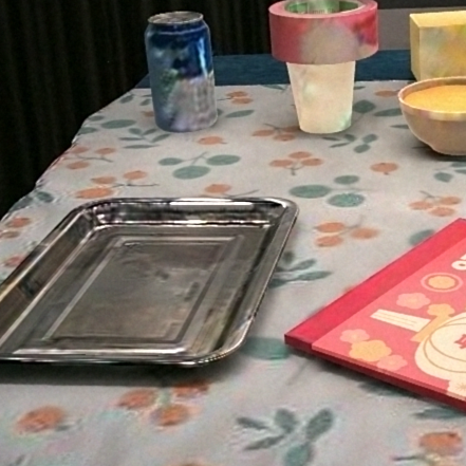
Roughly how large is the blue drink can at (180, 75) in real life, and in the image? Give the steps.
Physical span ≈ 12.7 cm
Opposite edges: (174, 12), (187, 131)
Span in pixels = √((187 − 174)² + (131 − 12)²) = 120 px
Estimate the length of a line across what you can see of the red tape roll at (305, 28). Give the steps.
Physical span ≈ 10.3 cm
Opposite edges: (270, 31), (376, 28)
Span in pixels = √((376 − 270)² + (31 − 28)²) = 106 px
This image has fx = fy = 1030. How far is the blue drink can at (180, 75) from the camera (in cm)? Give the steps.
Depth = focal length × physical span / span in pixels = 1030 × 12.7 / 120 = 109.0 cm
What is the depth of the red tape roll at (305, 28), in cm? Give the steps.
Depth = focal length × physical span / span in pixels = 1030 × 10.3 / 106 = 100.1 cm
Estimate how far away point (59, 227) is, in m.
0.81
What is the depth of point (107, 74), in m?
1.32
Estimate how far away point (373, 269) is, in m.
0.75
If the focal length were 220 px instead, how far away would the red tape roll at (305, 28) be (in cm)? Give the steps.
Depth = focal length × physical span / span in pixels = 220 × 10.3 / 106 = 21.4 cm
